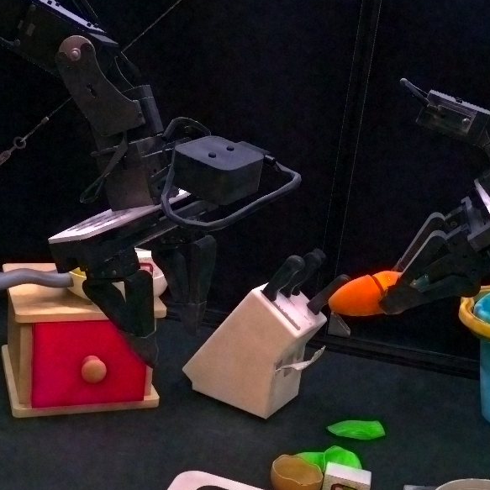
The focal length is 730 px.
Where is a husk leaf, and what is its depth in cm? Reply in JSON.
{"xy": [350, 431], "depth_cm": 73.4}
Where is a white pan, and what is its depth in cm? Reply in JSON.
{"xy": [22, 273], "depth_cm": 69.0}
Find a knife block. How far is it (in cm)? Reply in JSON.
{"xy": [223, 365], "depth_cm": 76.1}
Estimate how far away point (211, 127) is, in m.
0.93
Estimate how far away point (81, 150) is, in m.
0.99
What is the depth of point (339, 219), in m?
0.89
